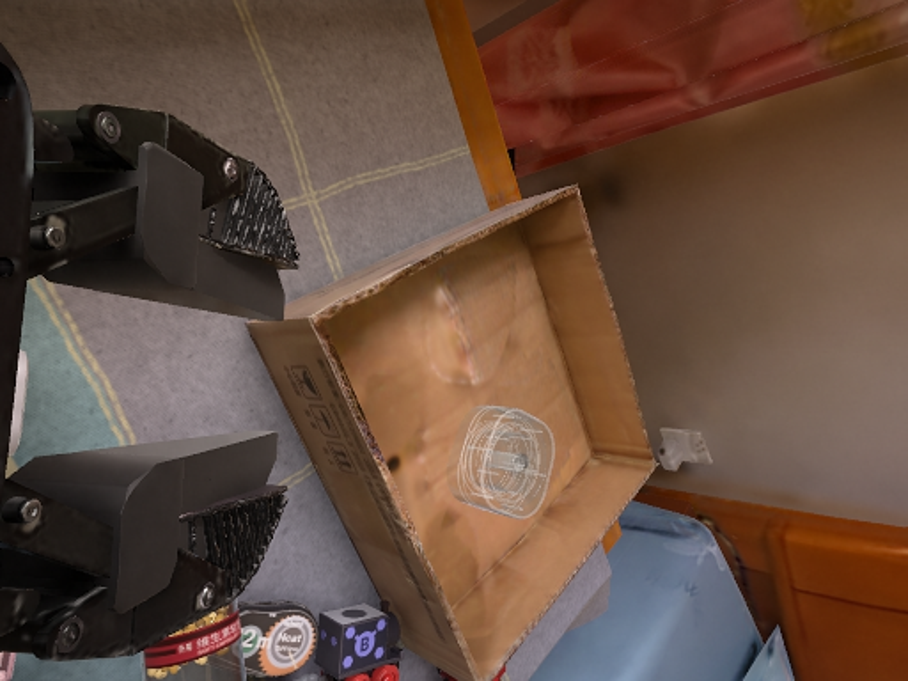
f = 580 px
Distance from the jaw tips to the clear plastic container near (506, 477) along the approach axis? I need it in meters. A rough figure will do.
0.22 meters.
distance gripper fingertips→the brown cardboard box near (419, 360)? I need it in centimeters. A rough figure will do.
Around 20 centimeters to the brown cardboard box near (419, 360).
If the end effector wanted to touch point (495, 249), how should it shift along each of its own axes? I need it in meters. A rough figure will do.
The TCP reaches point (495, 249) after a tool-frame translation of 0.06 meters to the right, 0.10 meters up and 0.26 meters forward.
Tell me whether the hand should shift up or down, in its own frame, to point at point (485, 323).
In gripper coordinates, pointing straight at point (485, 323) requires the gripper to move up.
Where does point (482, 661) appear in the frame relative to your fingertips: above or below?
In the frame, point (482, 661) is below the fingertips.
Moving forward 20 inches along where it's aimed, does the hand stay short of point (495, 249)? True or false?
false
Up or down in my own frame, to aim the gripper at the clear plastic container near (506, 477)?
For pointing at the clear plastic container near (506, 477), the required vertical shift in the tool frame is down.
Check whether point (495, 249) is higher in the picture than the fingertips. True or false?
True.
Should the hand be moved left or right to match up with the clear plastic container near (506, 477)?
Right, no doubt.
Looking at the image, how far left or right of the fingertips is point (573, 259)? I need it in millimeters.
116 millimeters to the right to line up with point (573, 259).
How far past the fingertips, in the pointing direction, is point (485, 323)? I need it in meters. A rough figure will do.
It's 0.25 meters.
